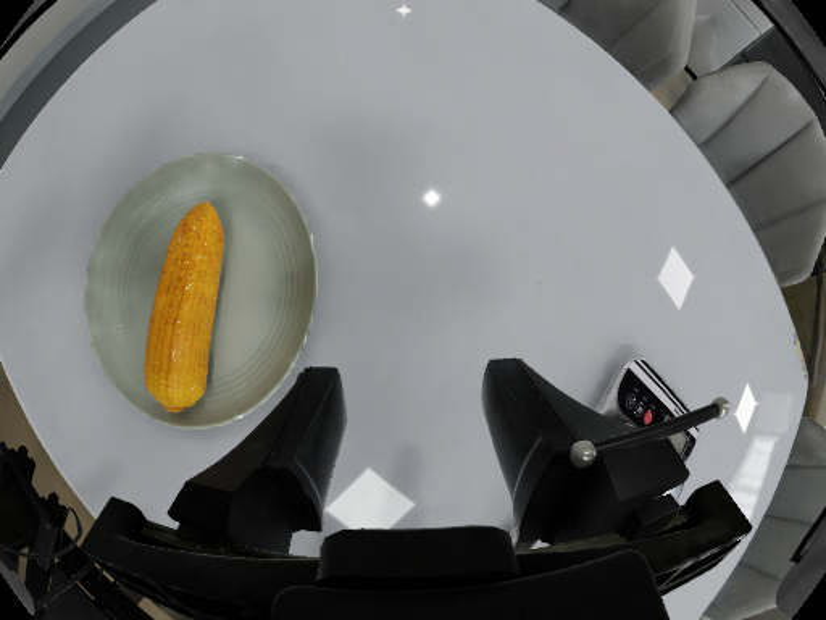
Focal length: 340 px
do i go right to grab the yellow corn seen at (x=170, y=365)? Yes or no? No.
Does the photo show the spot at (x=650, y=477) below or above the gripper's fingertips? In the photo, the spot at (x=650, y=477) is below the gripper's fingertips.
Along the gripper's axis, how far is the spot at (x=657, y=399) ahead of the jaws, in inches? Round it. The spot at (x=657, y=399) is 3 inches ahead.
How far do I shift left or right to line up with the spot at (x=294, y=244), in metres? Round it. Maybe 0.08 metres to the left.
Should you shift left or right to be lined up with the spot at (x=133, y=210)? Left.
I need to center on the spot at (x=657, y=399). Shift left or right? Pretty sure it's right.
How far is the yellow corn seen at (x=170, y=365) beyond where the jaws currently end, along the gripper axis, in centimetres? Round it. 3 centimetres in the pointing direction.
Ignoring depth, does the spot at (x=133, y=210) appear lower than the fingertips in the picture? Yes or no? No.
